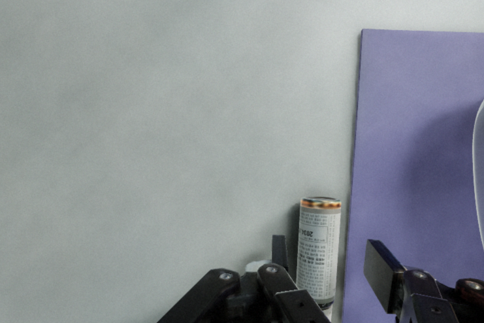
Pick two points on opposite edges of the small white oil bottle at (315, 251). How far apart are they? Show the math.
Physical size ≈ 2.3 cm
Edge pixels: (298, 251), (337, 253)
Apparent size = √((337 - 298)² + (253 - 251)²) = 39 px
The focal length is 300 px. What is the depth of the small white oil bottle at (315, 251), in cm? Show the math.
Depth = focal length × physical size / apparent size = 300 × 2.3 / 39 = 17.7 cm
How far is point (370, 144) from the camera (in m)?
0.18
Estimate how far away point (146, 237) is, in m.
0.19
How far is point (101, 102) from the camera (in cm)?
18.2
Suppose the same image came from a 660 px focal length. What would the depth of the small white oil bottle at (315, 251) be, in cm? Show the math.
Depth = focal length × physical size / apparent size = 660 × 2.3 / 39 = 38.9 cm
